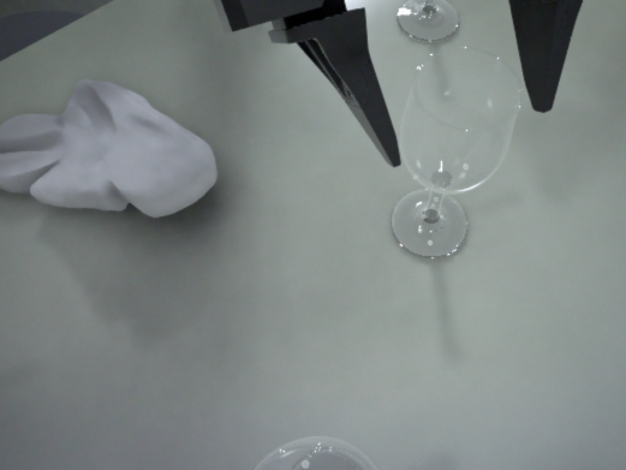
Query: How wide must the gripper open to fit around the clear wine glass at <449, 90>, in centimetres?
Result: 5.2
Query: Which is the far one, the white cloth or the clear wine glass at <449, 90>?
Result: white cloth
